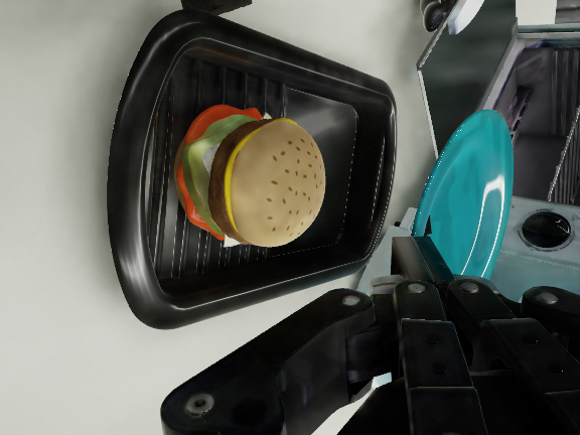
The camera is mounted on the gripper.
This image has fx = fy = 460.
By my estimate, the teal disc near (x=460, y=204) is 8.1 inches from the camera.
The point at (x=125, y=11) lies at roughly 8.4 inches from the camera.
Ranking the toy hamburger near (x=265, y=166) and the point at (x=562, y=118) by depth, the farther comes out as the point at (x=562, y=118).
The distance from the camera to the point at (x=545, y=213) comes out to 15.3 inches.
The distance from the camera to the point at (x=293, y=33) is 11.9 inches.
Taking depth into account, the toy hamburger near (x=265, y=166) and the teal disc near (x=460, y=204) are 3.6 inches apart.
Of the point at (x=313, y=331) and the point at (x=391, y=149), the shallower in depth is the point at (x=313, y=331).
